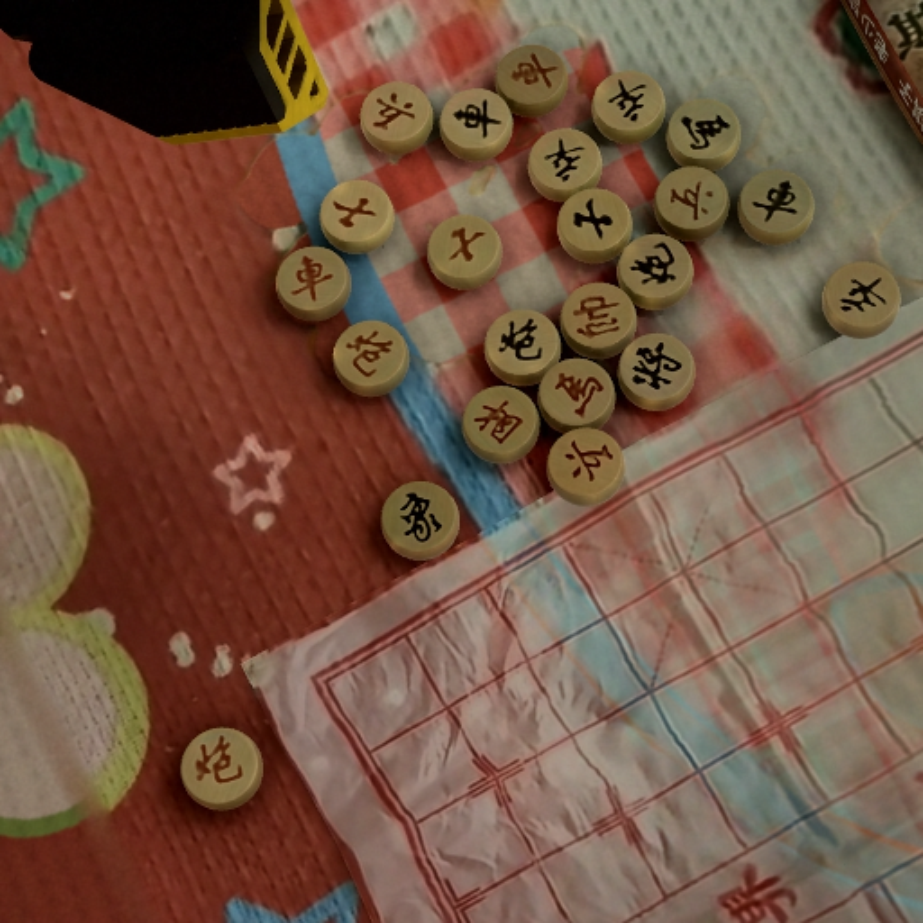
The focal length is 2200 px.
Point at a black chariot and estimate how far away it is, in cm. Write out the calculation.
Location: (473, 119)
Edges: (476, 88), (476, 161)
Size in pixels = 161 - 88 = 73 px
True size: about 2.7 cm
Depth = focal length * true size / size in pixels = 2200 * 2.7 / 73 = 81.4 cm
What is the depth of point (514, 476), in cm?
75.0
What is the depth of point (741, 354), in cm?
75.9
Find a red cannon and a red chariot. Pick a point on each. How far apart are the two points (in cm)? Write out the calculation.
Red cannon: pixel (217, 752), depth: about 71.2 cm
Red chariot: pixel (323, 282), depth: about 77.3 cm
Difference across the image: about 16.0 cm
Depth difference = 77.3 - 71.2 = 6.1 cm
Straight-line distance = sqrt(difference across the image^2 + depth difference^2) = sqrt(16.0^2 + 6.1^2) = 17.1 cm
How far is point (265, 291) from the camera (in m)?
0.786
